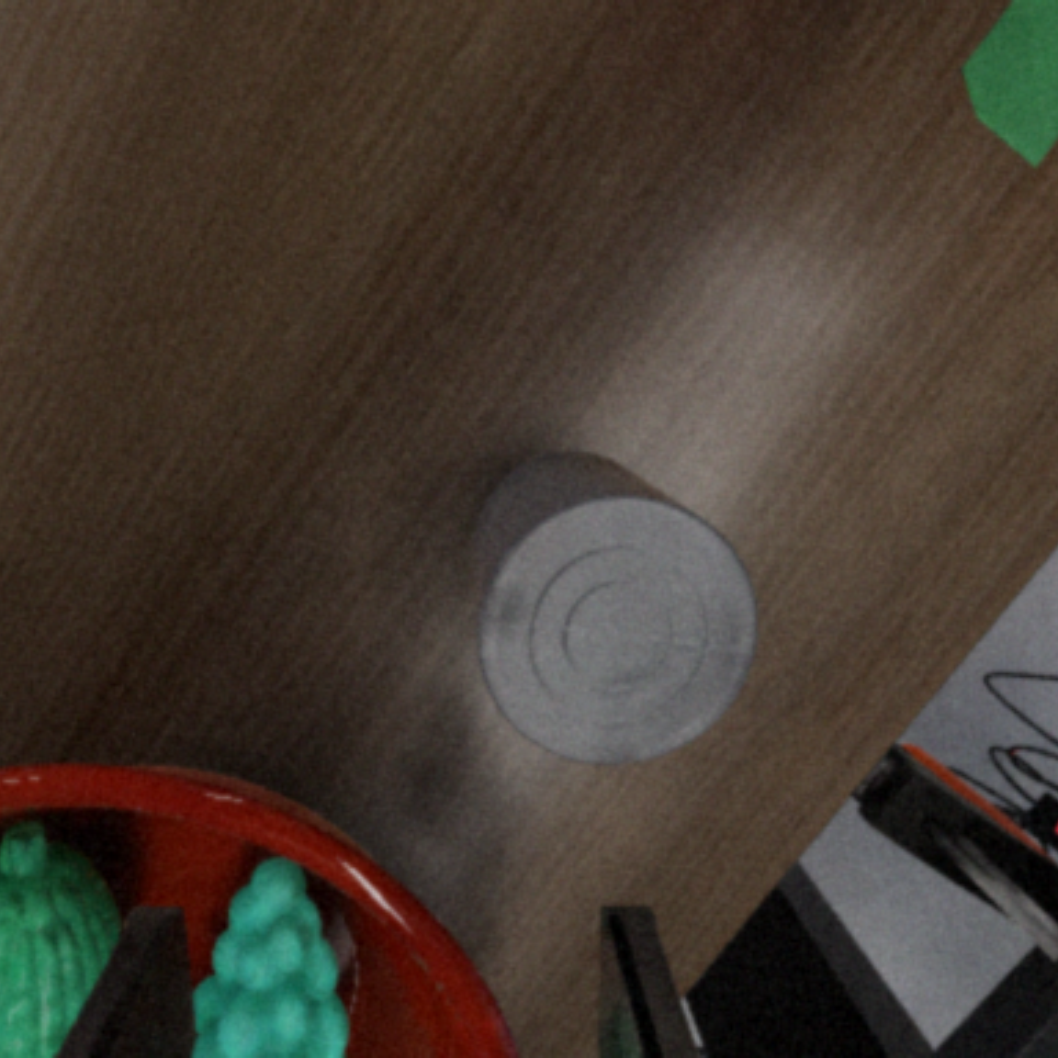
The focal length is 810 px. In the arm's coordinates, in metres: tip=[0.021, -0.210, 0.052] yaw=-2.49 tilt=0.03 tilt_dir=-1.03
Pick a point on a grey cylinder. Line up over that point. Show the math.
Grey cylinder: at (621, 588)
Where the gripper would land: (417, 710)
Gap right in the image ≈ 0.033 m
Gap up in the image ≈ 0.047 m
Image right, in the arm's axes = (cos(yaw), sin(yaw)) = (cos(-2.49), sin(-2.49)) = (-0.795, -0.606)
Image up, in the arm's axes = (-sin(yaw), cos(yaw)) = (0.606, -0.795)
Move = gap right * image right + gap up * image up = 0.033 * (-0.795, -0.606) + 0.047 * (0.606, -0.795) = (0.002, -0.057) m
Target = tip + move = (0.021, -0.210) + (0.002, -0.057) = (0.023, -0.267) m
Distance to move = sqrt(0.002^2 + (-0.057)^2) = 0.057 m
Lined up before moving (within 0.02 m)? 0.057 >= 0.02, so no
